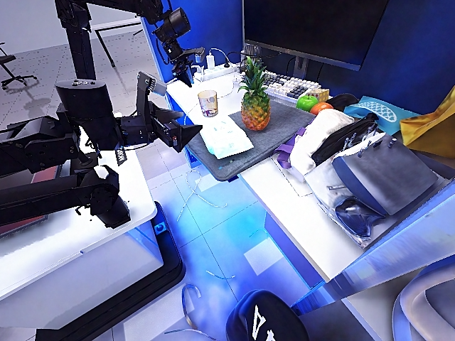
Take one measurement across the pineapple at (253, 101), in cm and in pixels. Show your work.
True size ≈ 20.2 cm
Edges: (252, 64), (255, 130)
Size in pixels = sqrt((255 - 252)^2 + (130 - 64)^2) = 66 px
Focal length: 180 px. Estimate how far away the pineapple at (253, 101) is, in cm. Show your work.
Distance from the camera = focal length * true size / size in pixels = 180 * 20.2 / 66 = 55.1 cm
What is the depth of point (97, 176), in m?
0.35
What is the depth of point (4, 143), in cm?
24.4
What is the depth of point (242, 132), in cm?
56.1
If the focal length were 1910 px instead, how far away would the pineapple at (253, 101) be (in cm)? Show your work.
Distance from the camera = focal length * true size / size in pixels = 1910 * 20.2 / 66 = 584.6 cm
